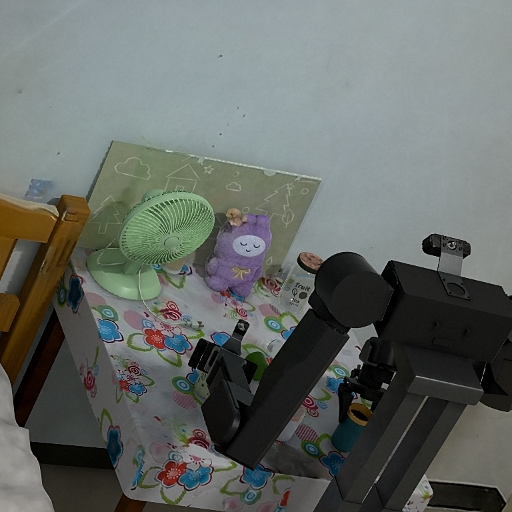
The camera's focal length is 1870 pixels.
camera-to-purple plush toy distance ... 15 ft.
